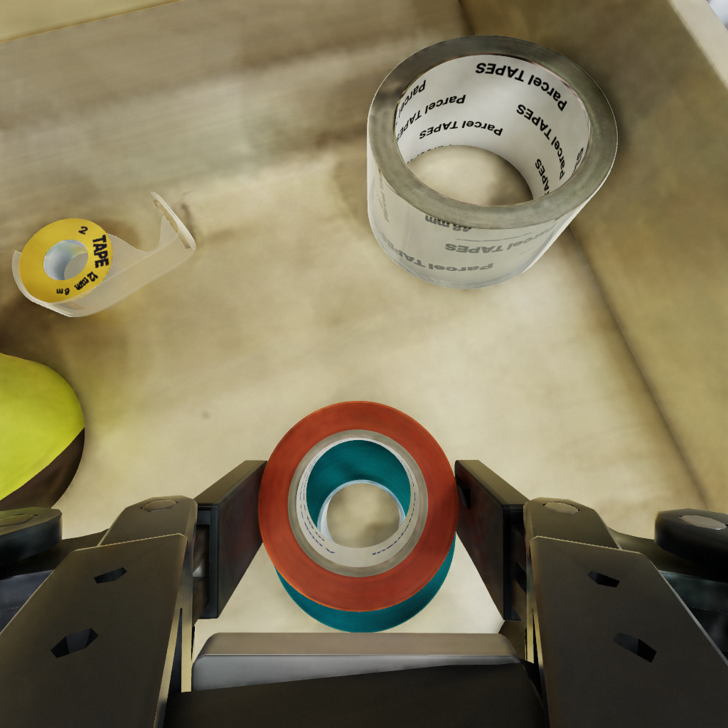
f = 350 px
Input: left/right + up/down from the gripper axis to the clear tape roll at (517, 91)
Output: Go 7.2 centimetres right and 16.7 centimetres up.
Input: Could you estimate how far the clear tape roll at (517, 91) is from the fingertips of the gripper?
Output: That's about 18.9 centimetres.
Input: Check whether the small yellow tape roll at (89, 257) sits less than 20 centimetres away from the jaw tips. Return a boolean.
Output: true
